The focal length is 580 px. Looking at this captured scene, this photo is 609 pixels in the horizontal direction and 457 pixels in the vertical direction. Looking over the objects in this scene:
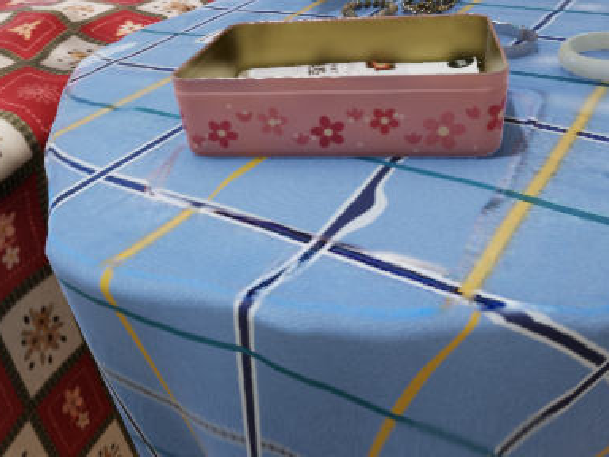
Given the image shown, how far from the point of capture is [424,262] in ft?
0.913

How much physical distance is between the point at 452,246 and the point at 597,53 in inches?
10.96

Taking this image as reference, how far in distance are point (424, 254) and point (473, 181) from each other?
72 mm

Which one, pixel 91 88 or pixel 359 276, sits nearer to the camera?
pixel 359 276

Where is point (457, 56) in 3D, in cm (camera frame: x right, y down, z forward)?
(12.3, -13.9, 46.5)

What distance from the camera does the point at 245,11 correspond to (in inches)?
25.62

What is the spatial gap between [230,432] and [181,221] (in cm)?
12.9

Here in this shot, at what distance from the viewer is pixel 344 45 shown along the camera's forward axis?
0.474 meters

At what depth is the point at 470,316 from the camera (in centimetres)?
25.2

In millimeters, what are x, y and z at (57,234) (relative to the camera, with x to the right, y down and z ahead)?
(-142, 3, 328)

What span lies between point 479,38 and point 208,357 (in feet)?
1.050

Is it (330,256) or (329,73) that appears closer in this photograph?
(330,256)

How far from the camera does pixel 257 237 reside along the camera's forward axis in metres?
0.308

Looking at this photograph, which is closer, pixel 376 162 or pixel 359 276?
pixel 359 276

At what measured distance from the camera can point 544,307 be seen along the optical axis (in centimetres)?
24.9

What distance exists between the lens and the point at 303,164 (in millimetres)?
365

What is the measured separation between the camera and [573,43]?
453 mm
